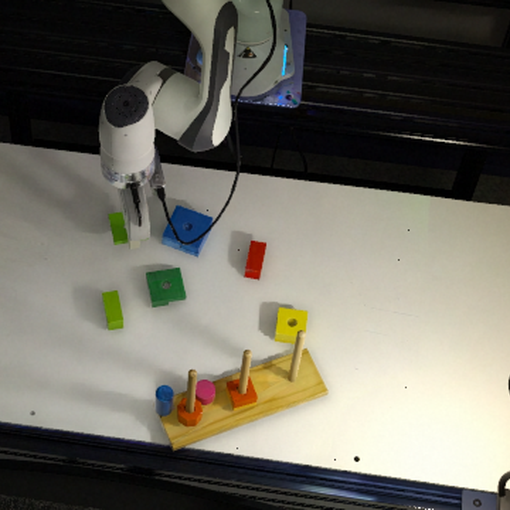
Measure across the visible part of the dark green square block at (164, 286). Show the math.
True size ≈ 6.2 cm
Edge pixels: (148, 290), (183, 283)
Apparent size = √((183 - 148)² + (290 - 283)²) = 36 px
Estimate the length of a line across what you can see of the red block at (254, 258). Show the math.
True size ≈ 6.6 cm
Edge pixels: (251, 278), (258, 242)
Apparent size = √((258 - 251)² + (278 - 242)²) = 37 px
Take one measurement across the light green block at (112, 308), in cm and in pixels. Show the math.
True size ≈ 6.5 cm
Edge pixels: (109, 291), (116, 328)
Apparent size = √((116 - 109)² + (328 - 291)²) = 38 px
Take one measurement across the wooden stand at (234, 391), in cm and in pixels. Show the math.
True size ≈ 27.9 cm
Edge pixels: (158, 419), (314, 362)
Apparent size = √((314 - 158)² + (419 - 362)²) = 166 px
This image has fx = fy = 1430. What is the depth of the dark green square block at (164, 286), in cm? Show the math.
Depth = focal length × true size / apparent size = 1430 × 6.2 / 36 = 246.3 cm
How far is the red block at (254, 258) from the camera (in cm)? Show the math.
Depth = focal length × true size / apparent size = 1430 × 6.6 / 37 = 255.1 cm
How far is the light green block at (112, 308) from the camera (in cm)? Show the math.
Depth = focal length × true size / apparent size = 1430 × 6.5 / 38 = 244.6 cm
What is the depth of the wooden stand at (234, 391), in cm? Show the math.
Depth = focal length × true size / apparent size = 1430 × 27.9 / 166 = 240.3 cm
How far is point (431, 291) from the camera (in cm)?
247.1
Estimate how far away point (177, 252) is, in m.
2.516
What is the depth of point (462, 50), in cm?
274.5
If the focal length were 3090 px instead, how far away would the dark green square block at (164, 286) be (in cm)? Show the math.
Depth = focal length × true size / apparent size = 3090 × 6.2 / 36 = 532.2 cm
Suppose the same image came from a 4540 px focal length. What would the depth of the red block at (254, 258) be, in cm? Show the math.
Depth = focal length × true size / apparent size = 4540 × 6.6 / 37 = 809.8 cm
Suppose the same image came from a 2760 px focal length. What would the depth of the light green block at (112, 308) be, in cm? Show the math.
Depth = focal length × true size / apparent size = 2760 × 6.5 / 38 = 472.1 cm
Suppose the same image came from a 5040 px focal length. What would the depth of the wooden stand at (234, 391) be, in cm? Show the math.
Depth = focal length × true size / apparent size = 5040 × 27.9 / 166 = 847.1 cm
